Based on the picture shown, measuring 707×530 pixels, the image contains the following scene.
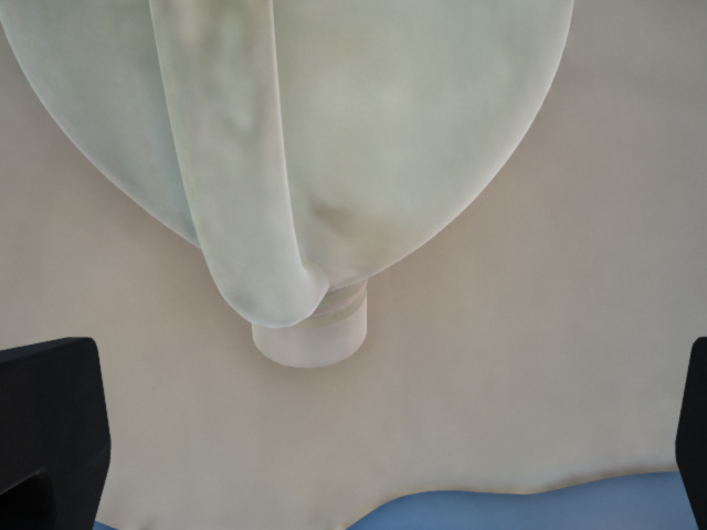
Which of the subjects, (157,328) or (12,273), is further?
(157,328)

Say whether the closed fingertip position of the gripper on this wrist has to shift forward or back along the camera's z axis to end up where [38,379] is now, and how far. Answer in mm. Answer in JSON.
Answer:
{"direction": "back", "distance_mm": 16}

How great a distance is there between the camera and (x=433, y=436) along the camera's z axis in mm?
308

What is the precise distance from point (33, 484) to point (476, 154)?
13.8cm

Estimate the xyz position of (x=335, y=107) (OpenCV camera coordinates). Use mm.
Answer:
(-4, -36, 185)

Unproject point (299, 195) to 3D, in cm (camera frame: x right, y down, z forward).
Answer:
(-1.4, -1.8, 21.0)

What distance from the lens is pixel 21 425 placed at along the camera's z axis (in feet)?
0.20

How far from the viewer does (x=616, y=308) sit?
0.29 metres

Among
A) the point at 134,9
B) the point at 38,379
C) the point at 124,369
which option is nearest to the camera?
the point at 38,379

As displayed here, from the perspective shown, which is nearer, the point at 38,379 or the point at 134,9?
the point at 38,379

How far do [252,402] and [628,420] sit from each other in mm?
137

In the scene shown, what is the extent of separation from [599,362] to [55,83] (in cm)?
20.6

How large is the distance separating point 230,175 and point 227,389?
14.7cm

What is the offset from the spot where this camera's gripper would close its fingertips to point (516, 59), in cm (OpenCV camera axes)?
(3.1, -5.7, 8.8)

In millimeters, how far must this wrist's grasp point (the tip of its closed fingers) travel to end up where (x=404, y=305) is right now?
225

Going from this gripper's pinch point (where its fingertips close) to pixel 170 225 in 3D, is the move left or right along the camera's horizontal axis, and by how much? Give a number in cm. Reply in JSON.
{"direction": "left", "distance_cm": 5.6}

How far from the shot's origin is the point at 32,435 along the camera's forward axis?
64 millimetres

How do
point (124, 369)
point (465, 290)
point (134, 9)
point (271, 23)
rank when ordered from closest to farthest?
point (271, 23) → point (134, 9) → point (124, 369) → point (465, 290)

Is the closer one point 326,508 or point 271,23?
point 271,23

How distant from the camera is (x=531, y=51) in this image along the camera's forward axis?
171 millimetres

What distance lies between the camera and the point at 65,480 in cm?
7.1

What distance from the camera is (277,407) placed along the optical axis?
11.66 inches

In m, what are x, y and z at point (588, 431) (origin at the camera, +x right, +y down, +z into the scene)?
(0.087, 0.061, 0.294)

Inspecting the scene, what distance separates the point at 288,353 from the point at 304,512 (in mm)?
72

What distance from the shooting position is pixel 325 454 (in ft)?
0.98

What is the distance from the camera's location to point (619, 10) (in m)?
0.27
